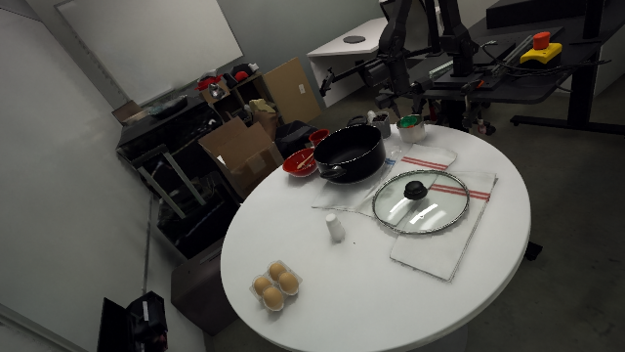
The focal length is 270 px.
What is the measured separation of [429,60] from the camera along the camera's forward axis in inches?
49.62

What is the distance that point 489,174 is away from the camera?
2.308 ft

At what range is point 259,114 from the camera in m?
1.457

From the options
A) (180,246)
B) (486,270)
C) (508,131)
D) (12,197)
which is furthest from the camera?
(508,131)

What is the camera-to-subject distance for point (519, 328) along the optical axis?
39.93 inches

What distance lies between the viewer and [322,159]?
3.357 feet

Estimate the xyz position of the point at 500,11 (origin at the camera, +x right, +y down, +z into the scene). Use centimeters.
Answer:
(82.1, -71.9, 118.8)

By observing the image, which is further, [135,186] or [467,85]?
[135,186]

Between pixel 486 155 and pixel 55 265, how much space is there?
1295 millimetres

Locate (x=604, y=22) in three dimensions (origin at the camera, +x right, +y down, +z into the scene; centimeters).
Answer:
(97.6, -51.3, 90.8)

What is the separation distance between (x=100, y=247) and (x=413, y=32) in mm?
2021

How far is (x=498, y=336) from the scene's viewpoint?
3.335 ft

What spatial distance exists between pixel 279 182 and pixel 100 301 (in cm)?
70.4

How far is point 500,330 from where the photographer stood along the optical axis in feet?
3.381

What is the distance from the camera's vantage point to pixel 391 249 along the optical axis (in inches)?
25.71

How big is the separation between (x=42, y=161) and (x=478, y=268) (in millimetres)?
1466

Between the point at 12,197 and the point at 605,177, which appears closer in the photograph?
the point at 12,197

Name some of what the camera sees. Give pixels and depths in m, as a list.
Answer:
- red striped towel (417,250): 0.616 m
- black pot (359,143): 1.046 m
- glass lid (423,211): 0.664 m
